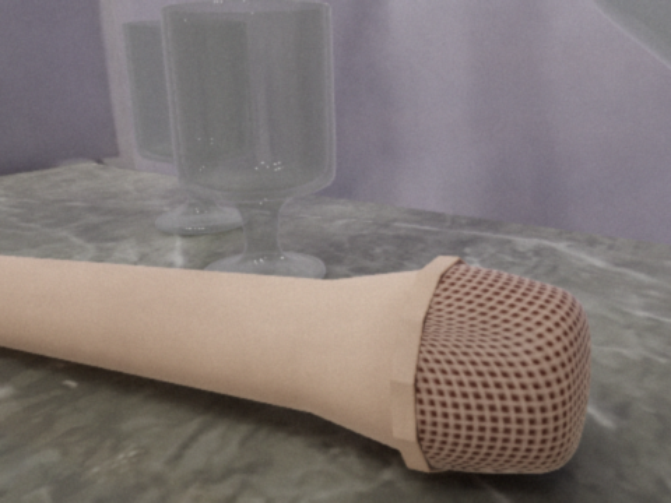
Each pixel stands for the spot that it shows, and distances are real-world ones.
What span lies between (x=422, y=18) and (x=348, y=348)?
0.375 metres

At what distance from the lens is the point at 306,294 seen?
162 millimetres

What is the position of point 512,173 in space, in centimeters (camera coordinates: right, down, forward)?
(12.2, -5.3, 45.3)

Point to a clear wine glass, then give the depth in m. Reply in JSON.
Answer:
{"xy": [253, 130], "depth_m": 0.247}

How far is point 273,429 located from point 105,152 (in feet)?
1.852

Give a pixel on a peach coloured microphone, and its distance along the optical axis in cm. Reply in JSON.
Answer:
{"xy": [273, 322], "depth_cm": 16.0}

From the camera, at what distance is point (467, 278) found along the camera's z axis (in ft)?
0.467

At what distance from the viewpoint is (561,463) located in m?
0.135

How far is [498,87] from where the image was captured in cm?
44.4

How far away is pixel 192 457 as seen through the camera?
16.6 cm

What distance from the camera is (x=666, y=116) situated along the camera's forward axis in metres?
0.383

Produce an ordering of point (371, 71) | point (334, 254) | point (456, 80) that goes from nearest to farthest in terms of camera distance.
point (334, 254) → point (456, 80) → point (371, 71)

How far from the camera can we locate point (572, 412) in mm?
130

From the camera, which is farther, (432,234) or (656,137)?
(656,137)

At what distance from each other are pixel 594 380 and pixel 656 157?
0.246 meters

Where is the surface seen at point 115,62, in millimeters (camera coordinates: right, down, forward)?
(-220, -190, 670)

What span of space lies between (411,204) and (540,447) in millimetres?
392

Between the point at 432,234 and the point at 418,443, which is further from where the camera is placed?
the point at 432,234

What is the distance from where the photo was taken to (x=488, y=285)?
0.139 metres
